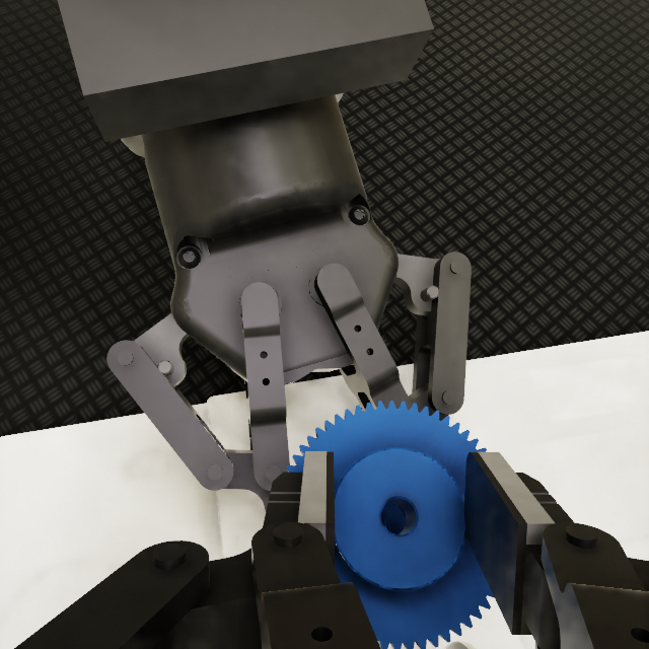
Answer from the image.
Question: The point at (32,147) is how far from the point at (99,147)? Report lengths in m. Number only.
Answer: 0.038

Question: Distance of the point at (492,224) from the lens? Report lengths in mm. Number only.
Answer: 333

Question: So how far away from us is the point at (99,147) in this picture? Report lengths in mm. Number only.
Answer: 348

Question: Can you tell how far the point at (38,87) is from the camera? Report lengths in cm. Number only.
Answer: 36.7

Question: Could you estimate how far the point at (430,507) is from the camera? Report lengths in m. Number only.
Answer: 0.146

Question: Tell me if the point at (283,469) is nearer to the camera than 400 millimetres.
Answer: Yes.

